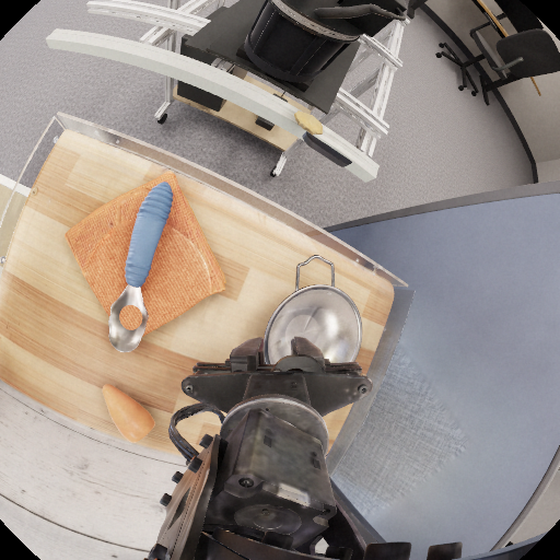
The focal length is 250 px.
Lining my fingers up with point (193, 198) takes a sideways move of 7.0 cm left.
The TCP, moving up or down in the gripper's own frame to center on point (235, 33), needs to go 33.2 cm up.
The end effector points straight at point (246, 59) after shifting 3.3 cm left and 28.3 cm up.
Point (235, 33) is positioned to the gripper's left.
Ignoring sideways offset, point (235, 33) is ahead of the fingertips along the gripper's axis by 1.5 cm.
